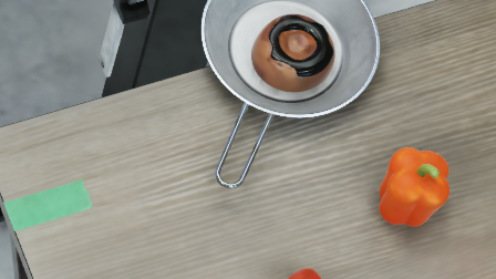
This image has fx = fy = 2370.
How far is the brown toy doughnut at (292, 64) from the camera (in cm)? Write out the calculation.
True span ≈ 6.2 cm
Edges: (265, 82), (322, 25)
Span in the image = √((322 − 265)² + (82 − 25)²) = 81 px
Distance = focal length × true span ÷ span in the image = 2370 × 6.2 ÷ 81 = 181.4 cm
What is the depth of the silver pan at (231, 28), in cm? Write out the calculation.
True span ≈ 12.5 cm
Edges: (217, 76), (378, 61)
Span in the image = √((378 − 217)² + (76 − 61)²) = 162 px
Distance = focal length × true span ÷ span in the image = 2370 × 12.5 ÷ 162 = 182.9 cm
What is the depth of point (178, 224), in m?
1.721
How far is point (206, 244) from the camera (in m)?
1.717
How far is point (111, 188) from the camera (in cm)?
172.6
